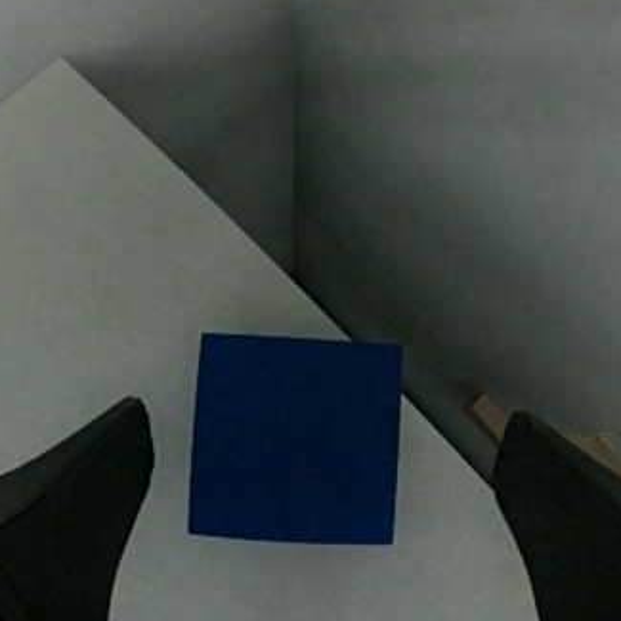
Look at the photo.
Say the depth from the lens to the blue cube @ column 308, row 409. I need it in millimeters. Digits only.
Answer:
115
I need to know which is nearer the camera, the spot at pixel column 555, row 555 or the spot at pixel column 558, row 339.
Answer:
spot at pixel column 555, row 555
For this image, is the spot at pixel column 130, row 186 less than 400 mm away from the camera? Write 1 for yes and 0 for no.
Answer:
1
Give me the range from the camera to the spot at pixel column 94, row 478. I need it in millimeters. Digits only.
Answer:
86
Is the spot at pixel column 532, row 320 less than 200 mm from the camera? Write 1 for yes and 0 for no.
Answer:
0
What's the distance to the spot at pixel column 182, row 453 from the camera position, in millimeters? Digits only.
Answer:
159
